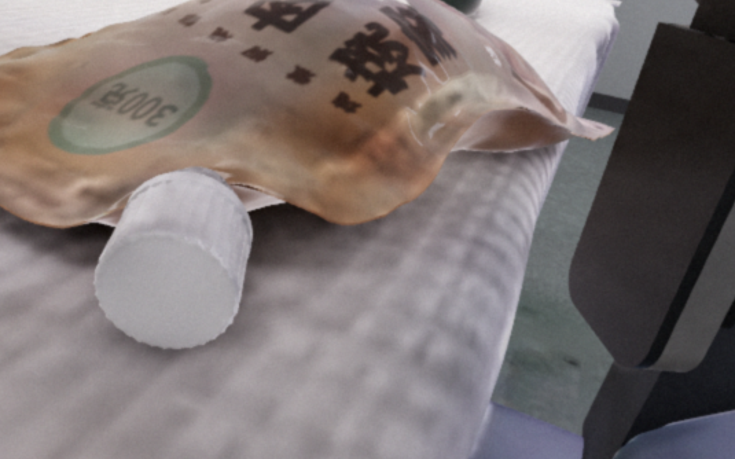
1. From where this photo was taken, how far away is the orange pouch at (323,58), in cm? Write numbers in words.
thirteen centimetres
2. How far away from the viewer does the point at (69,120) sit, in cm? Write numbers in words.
twelve centimetres
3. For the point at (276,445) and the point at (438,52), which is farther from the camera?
the point at (438,52)
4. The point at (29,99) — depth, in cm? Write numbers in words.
twelve centimetres
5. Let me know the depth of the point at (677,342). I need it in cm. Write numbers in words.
eight centimetres
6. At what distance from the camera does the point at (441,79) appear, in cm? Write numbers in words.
fourteen centimetres
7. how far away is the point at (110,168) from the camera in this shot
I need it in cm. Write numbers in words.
eleven centimetres
